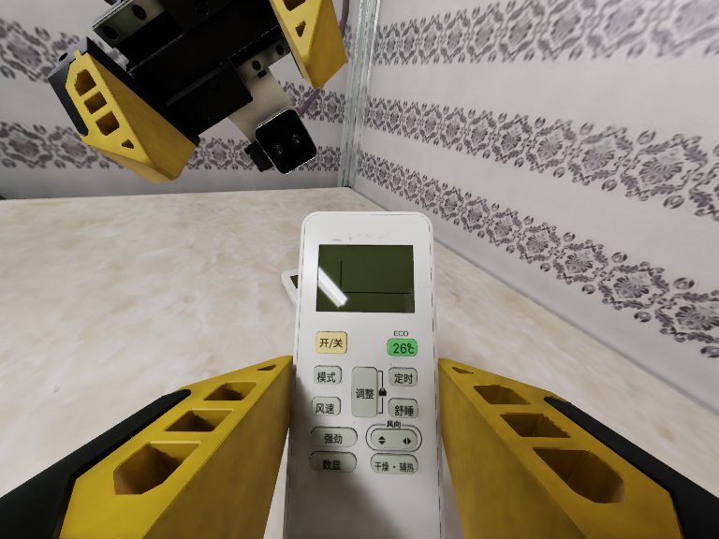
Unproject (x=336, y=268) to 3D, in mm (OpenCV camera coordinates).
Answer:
(-9, -1, 89)

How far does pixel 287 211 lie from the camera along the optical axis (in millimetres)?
502

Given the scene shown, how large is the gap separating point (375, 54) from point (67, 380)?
780 millimetres

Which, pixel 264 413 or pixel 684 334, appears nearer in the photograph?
pixel 264 413

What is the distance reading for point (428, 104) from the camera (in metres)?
0.479

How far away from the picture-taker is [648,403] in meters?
0.238

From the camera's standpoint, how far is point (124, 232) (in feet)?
1.144

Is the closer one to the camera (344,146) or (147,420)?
(147,420)

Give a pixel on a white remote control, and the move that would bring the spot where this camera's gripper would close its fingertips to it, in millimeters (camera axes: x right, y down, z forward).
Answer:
(370, 325), offset (2, -19, -7)

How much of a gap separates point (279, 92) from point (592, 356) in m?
0.450

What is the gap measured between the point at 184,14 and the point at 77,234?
1.271 ft

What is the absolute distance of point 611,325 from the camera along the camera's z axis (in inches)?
12.63

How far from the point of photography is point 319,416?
0.259 feet

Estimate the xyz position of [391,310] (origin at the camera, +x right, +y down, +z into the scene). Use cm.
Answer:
(1.2, 1.5, 8.5)

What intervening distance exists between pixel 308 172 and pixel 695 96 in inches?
27.29

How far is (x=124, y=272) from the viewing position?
28.1 cm

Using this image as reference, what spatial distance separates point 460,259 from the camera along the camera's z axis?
435 millimetres

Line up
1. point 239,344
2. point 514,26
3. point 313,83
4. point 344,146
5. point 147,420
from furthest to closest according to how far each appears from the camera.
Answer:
point 344,146 > point 514,26 > point 239,344 > point 313,83 > point 147,420
